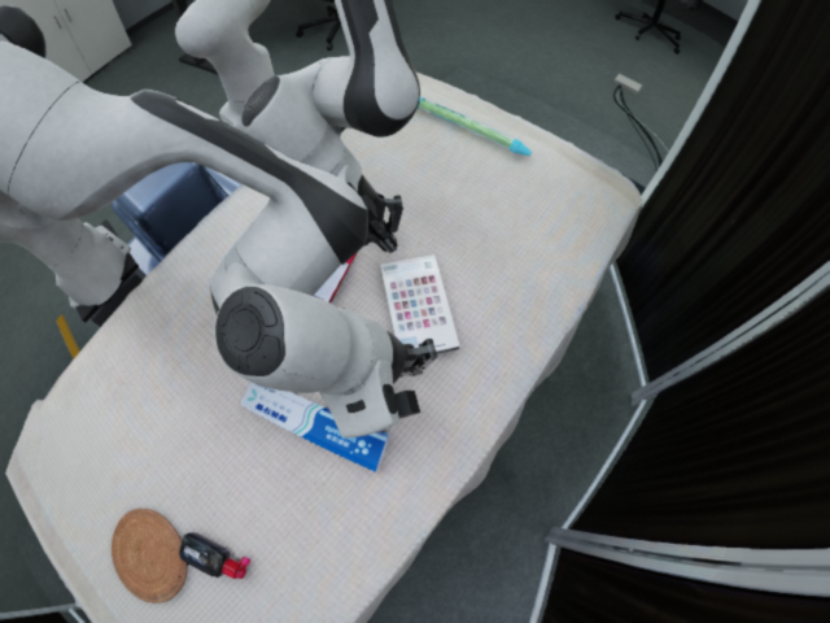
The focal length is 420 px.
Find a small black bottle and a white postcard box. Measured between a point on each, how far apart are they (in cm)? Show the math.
Small black bottle: at (197, 557), depth ≈ 47.8 cm
White postcard box: at (409, 287), depth ≈ 68.3 cm
Offset across the image ≈ 50.3 cm
Depth offset = 68.3 - 47.8 = 20.5 cm
Straight-line distance = √(offset across the image² + depth offset²) = √(50.3² + 20.5²) = 54.3 cm
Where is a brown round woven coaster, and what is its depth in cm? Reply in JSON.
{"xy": [149, 573], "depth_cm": 47.8}
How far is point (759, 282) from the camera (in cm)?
72.3
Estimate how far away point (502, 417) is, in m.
0.609
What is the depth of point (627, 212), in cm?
78.4
